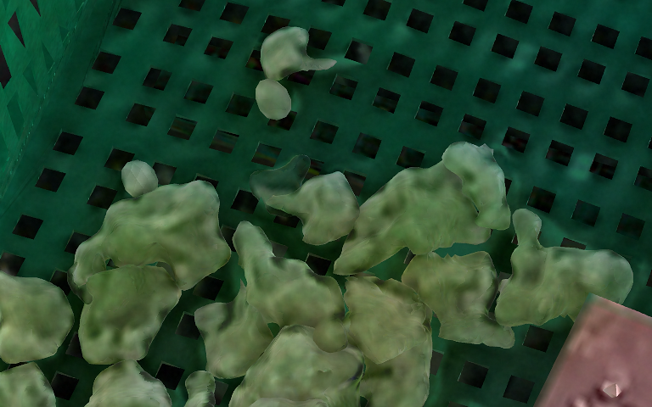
the cut floret seen at (171, 229)–point (42, 166) distance: 0.083 m
the green vegetable scrap seen at (423, 225) distance to camera: 0.955 m
depth of the cut floret seen at (171, 229): 0.974 m
point (104, 238) observed depth: 0.984 m
